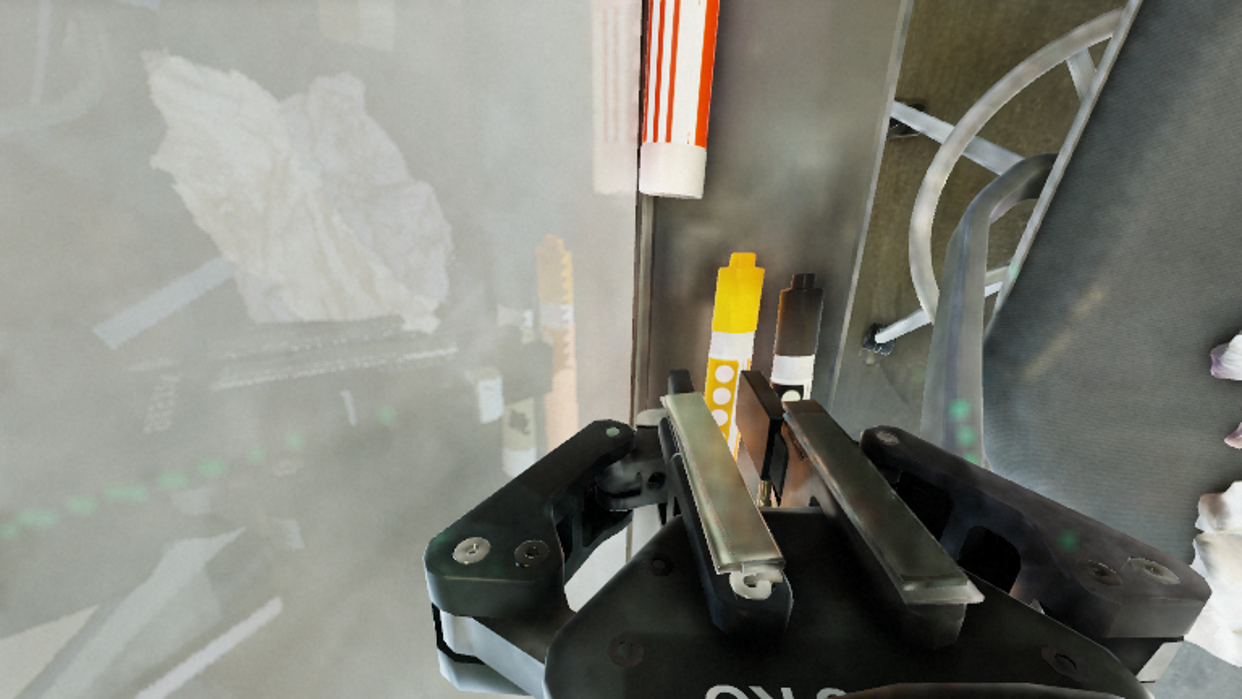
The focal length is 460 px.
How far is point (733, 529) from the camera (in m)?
0.075
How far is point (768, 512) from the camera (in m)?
0.094
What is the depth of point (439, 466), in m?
0.106
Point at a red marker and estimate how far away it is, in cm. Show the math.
Location: (667, 109)
Opposite edges: (645, 96), (709, 99)
Size in the image = √((709 − 645)² + (99 − 96)²) = 64 px
Physical size ≈ 2.3 cm
Depth = focal length × physical size / size in the image = 460 × 2.3 / 64 = 16.5 cm
